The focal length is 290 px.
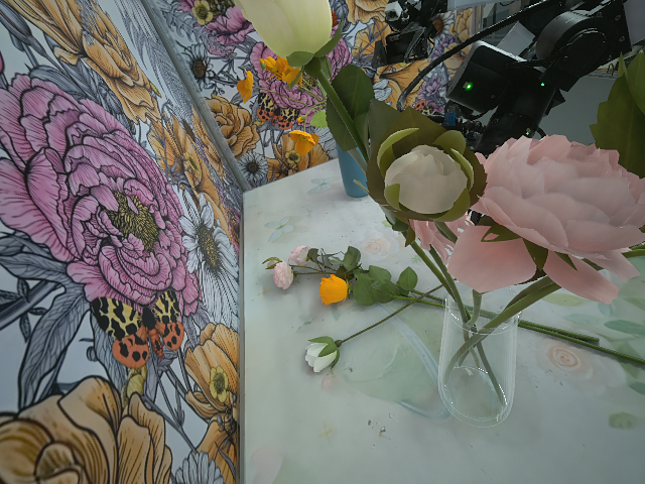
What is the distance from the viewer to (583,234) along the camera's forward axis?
0.095 metres

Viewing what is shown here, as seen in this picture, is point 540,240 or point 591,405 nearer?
point 540,240

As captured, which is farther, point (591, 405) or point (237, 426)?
point (237, 426)

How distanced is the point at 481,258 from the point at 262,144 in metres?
1.101

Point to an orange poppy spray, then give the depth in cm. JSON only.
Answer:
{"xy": [306, 138], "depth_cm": 54.1}

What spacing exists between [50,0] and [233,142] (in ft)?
2.180

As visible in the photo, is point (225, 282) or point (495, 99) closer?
point (495, 99)

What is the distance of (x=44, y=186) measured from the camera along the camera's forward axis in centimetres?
29.2

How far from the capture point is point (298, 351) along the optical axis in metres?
0.520

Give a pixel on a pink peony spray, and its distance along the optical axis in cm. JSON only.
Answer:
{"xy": [528, 229], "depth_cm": 10.3}

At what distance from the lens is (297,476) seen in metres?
0.378

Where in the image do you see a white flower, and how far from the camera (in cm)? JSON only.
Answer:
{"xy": [319, 349], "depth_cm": 48.3}

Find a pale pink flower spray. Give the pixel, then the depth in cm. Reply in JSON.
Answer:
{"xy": [352, 253], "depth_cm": 60.6}

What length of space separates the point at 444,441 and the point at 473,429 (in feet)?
0.128

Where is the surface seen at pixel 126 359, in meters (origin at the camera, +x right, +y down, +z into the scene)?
(-0.209, 0.125, 0.308)

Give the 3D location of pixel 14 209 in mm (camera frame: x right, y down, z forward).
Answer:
(-269, -29, 252)

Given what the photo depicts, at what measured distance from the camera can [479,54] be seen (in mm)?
360

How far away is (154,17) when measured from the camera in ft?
2.709

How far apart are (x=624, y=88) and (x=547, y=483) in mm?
390

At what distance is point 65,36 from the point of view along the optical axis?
42.3 cm

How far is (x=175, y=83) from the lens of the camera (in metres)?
0.873
